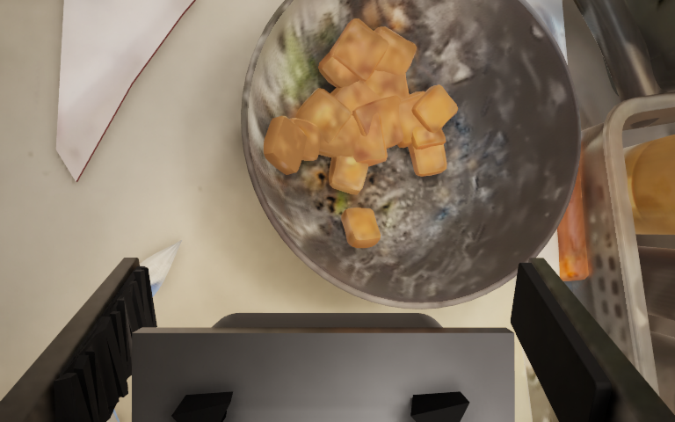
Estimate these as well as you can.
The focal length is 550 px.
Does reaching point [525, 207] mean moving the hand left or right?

right

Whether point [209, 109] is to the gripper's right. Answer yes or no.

no

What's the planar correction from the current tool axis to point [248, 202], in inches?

left 1.9 inches, down 1.6 inches

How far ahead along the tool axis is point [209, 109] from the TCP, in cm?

17.6 centimetres

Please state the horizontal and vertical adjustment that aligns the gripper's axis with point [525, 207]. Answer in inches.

right 4.0 inches, down 1.5 inches

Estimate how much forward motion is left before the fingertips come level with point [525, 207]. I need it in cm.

14.8 centimetres

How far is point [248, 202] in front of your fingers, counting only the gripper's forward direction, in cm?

15.9 centimetres

